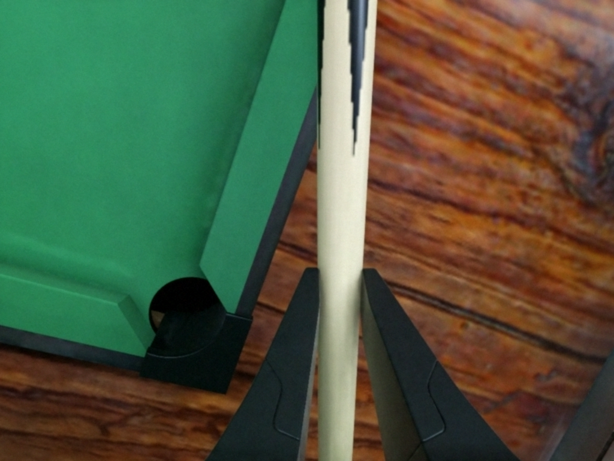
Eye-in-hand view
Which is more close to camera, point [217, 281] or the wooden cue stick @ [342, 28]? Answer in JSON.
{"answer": "wooden cue stick @ [342, 28]"}

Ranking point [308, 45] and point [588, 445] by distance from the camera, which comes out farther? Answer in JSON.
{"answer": "point [588, 445]"}

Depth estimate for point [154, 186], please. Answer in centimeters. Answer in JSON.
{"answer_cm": 15.6}

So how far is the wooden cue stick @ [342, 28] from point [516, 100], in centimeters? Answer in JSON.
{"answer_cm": 19.0}

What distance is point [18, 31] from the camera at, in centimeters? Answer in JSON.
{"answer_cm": 13.5}

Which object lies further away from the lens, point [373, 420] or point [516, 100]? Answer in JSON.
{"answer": "point [373, 420]"}

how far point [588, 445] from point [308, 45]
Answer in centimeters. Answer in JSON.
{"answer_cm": 35.7}

